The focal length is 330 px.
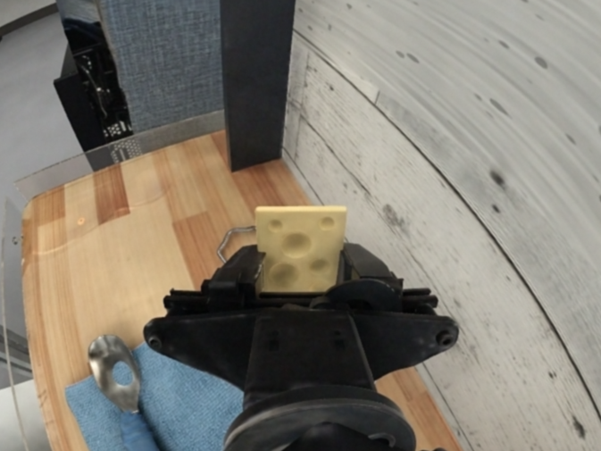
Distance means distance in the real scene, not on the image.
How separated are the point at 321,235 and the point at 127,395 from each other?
146mm

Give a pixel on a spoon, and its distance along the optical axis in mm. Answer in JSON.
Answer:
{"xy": [110, 353], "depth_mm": 167}

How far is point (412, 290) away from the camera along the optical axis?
0.117m

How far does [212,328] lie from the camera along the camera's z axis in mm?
91

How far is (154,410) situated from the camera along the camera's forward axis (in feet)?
0.510

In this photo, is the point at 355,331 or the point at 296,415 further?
the point at 355,331

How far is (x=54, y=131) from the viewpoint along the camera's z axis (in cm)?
100.4

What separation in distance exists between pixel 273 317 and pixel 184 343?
3.1 cm

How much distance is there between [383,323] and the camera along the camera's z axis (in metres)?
0.092

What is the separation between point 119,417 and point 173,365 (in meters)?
0.049

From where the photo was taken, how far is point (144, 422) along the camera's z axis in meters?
0.146

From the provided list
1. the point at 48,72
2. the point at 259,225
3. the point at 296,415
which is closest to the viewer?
the point at 296,415

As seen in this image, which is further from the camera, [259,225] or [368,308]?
[259,225]

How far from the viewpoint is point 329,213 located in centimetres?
13.1

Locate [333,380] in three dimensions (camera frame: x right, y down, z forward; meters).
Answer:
(0.007, 0.032, 0.063)

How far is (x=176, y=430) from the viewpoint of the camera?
0.497 feet

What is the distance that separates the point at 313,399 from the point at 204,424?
0.483 ft

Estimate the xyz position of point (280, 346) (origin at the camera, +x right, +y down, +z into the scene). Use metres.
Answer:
(-0.005, 0.029, 0.074)
